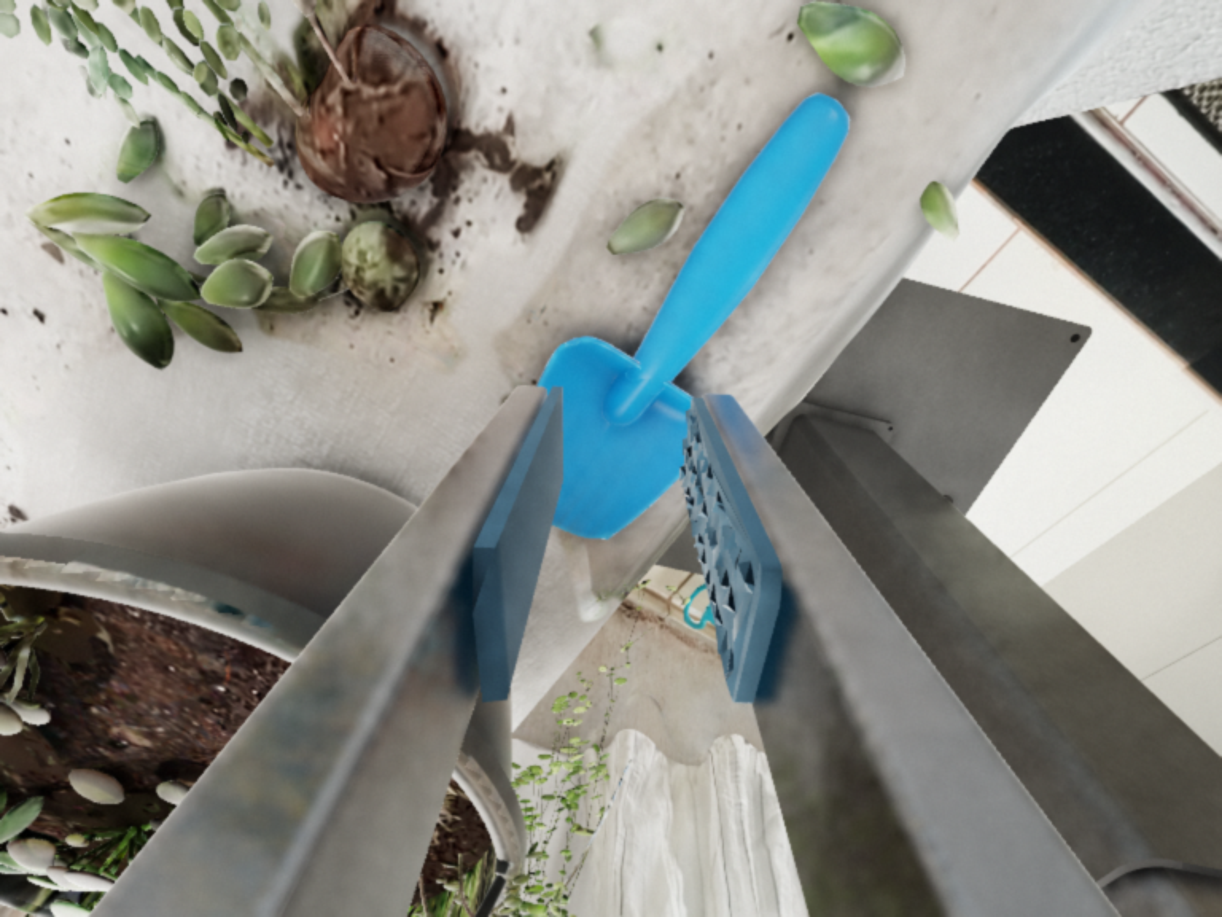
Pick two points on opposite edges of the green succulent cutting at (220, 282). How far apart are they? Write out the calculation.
Real span ≈ 5.8 cm
Edges: (220, 351), (222, 194)
Span in the image = √((222 - 220)² + (351 - 194)²) = 157 px
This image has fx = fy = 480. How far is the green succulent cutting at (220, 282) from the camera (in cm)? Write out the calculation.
Depth = focal length × real span / span in the image = 480 × 5.8 / 157 = 17.7 cm
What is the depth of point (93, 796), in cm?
19.1
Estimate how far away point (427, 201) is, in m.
0.18
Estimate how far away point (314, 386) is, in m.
0.21
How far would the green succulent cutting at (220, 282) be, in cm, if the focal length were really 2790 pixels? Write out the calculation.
Depth = focal length × real span / span in the image = 2790 × 5.8 / 157 = 103.1 cm
